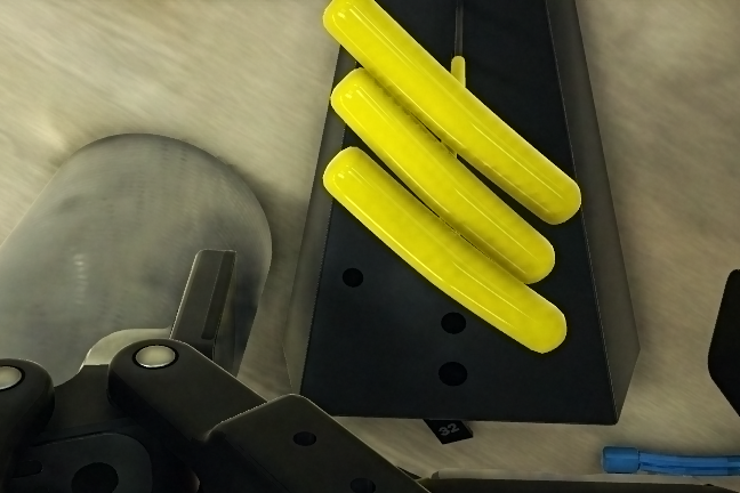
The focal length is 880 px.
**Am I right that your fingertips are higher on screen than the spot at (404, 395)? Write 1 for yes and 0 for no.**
1

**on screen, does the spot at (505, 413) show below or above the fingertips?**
below

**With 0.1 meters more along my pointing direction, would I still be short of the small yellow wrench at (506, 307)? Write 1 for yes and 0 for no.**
0

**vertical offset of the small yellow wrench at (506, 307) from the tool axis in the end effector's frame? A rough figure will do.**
down: 0.03 meters

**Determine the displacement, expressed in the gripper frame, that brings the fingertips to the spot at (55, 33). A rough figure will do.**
left: 0.13 meters; up: 0.01 meters; forward: 0.18 meters

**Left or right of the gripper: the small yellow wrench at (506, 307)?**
right

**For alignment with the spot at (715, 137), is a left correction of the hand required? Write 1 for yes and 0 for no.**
0

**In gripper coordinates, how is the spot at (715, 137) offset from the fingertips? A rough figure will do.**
right: 0.12 meters; down: 0.02 meters; forward: 0.15 meters

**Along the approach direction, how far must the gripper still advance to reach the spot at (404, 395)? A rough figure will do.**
0.15 meters

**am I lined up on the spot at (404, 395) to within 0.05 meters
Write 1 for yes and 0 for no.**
0

